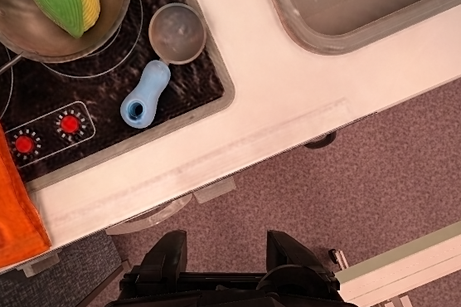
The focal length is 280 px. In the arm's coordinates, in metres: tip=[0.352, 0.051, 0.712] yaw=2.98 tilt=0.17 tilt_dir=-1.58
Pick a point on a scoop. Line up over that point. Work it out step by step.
Scoop: pixel (184, 42)
Going straight down, the gripper lands at: (220, 190)
Offset right in the picture ≈ -0.029 m
Offset up in the picture ≈ 0.139 m
Picture right, in the arm's axes = (cos(yaw), sin(yaw)) = (cos(2.98), sin(2.98)) = (-0.987, 0.161)
Picture up, in the arm's axes = (-sin(yaw), cos(yaw)) = (-0.161, -0.987)
Move = offset right · picture right + offset up · picture up = -0.029 · (-0.987, 0.161) + 0.139 · (-0.161, -0.987) = (0.006, -0.142) m
Goal = tip + move = (0.352, 0.051) + (0.006, -0.142) = (0.358, -0.091) m
Distance to move = √(0.006² + (-0.142)²) = 0.142 m
Already lined up (within 0.02 m)? 0.142 ≥ 0.02, so no
